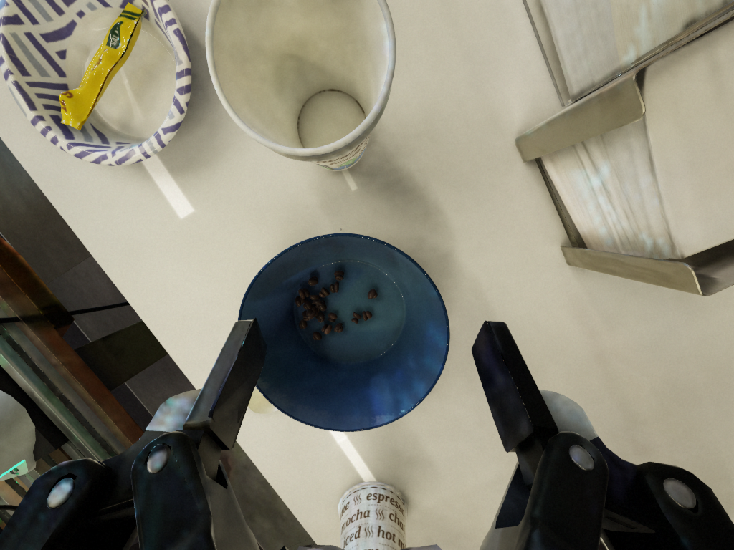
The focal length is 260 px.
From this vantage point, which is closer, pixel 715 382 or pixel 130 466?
pixel 130 466

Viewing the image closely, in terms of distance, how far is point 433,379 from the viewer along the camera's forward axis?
223 mm

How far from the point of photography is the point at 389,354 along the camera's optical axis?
0.913ft

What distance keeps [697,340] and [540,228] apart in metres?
0.22

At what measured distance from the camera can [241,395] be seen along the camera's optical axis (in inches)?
3.45

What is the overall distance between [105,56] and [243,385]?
0.962 feet

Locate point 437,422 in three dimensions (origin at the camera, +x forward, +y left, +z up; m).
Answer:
(0.307, -0.083, -0.173)

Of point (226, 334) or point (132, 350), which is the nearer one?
point (226, 334)

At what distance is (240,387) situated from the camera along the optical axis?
0.09m

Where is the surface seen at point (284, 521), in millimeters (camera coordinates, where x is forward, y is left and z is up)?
(1444, 458, -1365)

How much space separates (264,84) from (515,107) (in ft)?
0.71

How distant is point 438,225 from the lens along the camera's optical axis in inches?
10.26

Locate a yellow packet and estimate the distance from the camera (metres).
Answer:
(78, 101), 0.212 metres

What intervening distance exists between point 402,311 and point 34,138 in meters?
0.40

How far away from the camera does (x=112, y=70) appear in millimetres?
212

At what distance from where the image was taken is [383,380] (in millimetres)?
261

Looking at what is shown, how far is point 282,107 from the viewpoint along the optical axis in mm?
193

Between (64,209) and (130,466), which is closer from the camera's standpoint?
(130,466)
